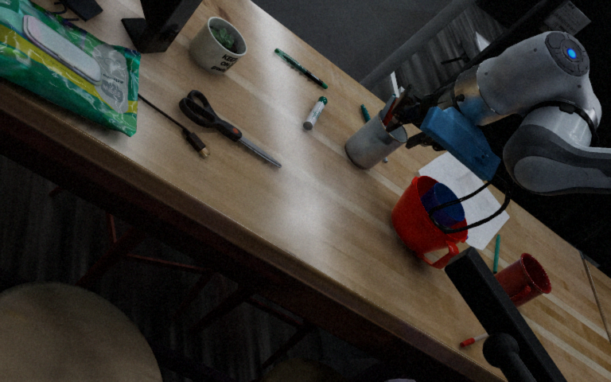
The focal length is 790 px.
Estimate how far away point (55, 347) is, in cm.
117.7
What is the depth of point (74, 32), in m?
1.067
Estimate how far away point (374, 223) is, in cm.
138.2
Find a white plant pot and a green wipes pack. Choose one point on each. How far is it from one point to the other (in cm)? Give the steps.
White plant pot: at (213, 56), depth: about 125.9 cm
Green wipes pack: at (77, 76), depth: about 99.8 cm
Gap across the image: about 15.7 cm
Depth gap = 125.9 - 99.8 = 26.1 cm
Distance = sqrt(gap across the image^2 + depth gap^2) = sqrt(15.7^2 + 26.1^2) = 30.5 cm
